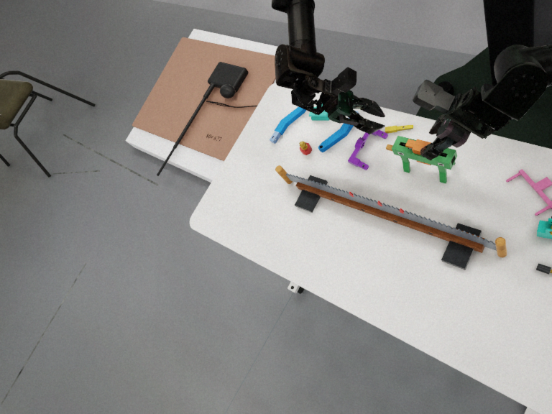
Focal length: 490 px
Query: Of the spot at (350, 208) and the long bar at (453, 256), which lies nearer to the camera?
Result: The long bar at (453, 256).
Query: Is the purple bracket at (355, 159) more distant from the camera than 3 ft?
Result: Yes.
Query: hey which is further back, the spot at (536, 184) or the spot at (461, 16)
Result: The spot at (461, 16).
